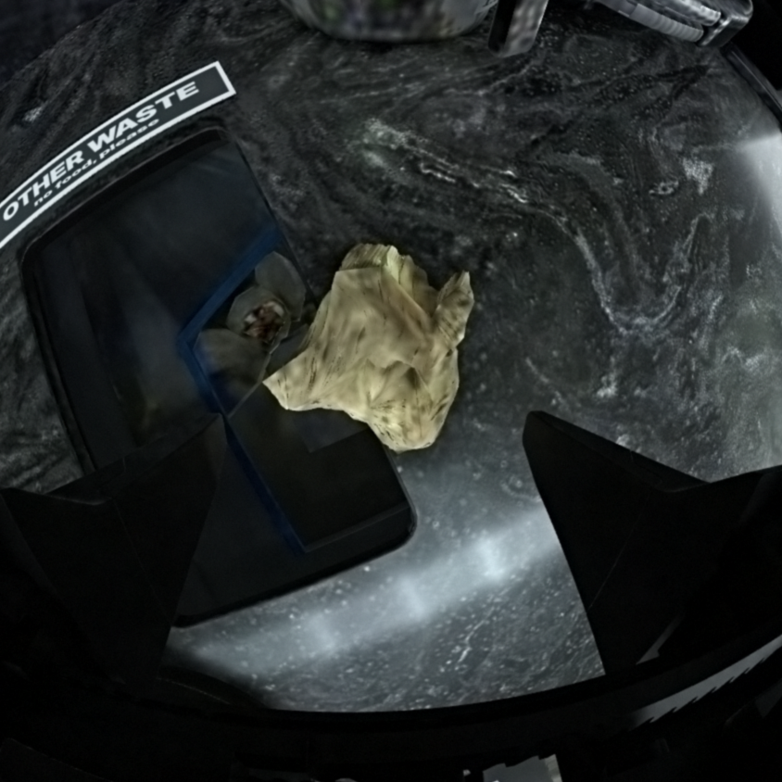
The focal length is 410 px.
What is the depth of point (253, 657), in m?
0.180
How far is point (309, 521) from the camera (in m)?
0.579
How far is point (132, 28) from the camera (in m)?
0.180
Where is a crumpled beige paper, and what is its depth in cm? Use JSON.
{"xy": [387, 358], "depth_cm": 14.6}
